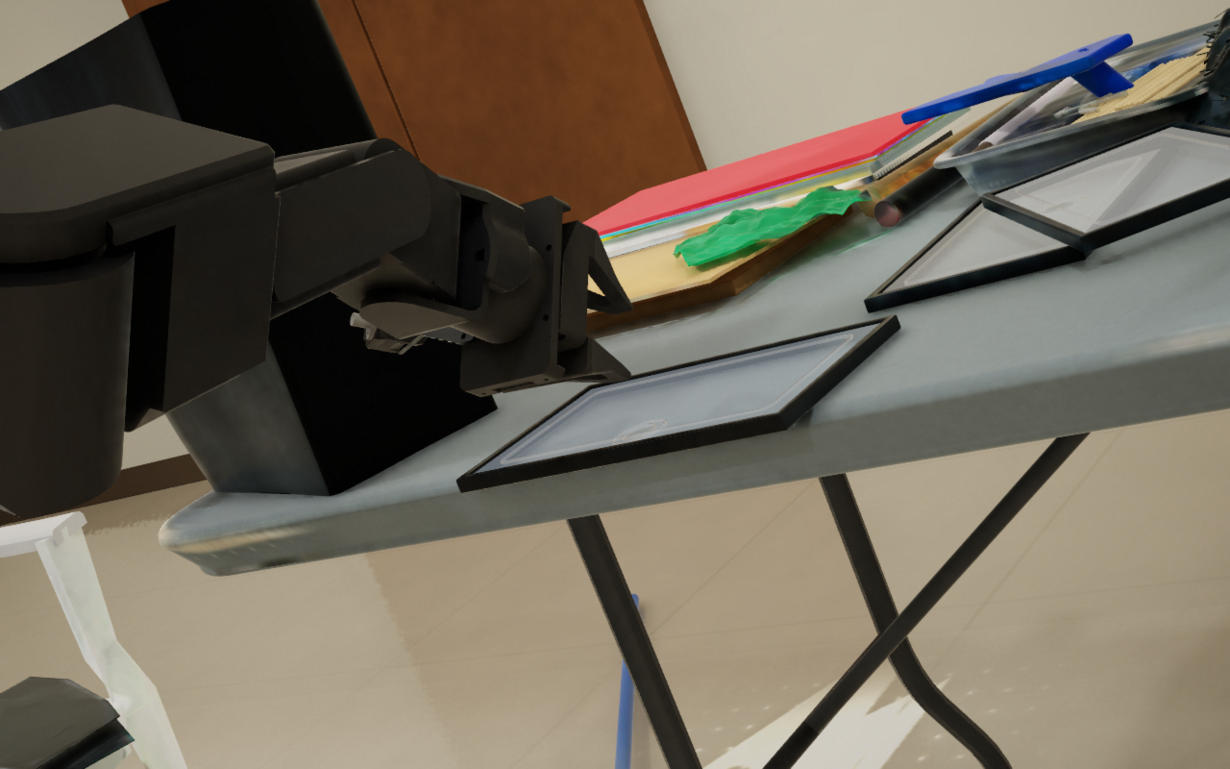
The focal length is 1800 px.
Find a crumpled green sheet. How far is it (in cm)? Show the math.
Location: (759, 227)
Edge pixels: (673, 251), (858, 190)
Apparent size = sqrt((858 - 673)^2 + (251 - 190)^2) = 195 px
True size: about 15.6 cm
Distance = focal length * true size / apparent size = 1800 * 15.6 / 195 = 144.0 cm
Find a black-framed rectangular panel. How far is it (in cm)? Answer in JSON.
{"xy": [750, 394], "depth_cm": 100.9}
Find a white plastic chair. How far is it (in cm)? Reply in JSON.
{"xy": [79, 585], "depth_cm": 215.7}
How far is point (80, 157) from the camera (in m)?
0.66
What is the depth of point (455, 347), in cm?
126.8
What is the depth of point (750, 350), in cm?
110.9
